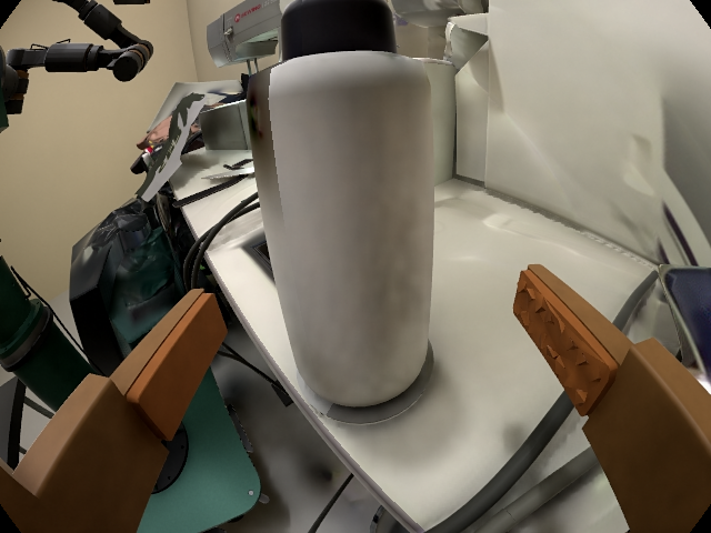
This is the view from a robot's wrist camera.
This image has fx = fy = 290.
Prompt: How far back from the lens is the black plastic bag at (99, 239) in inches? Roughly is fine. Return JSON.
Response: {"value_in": 27}

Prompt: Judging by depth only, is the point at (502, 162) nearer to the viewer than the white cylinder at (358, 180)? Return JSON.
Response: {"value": false}

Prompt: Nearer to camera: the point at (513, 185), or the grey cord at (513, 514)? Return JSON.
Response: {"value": "grey cord at (513, 514)"}

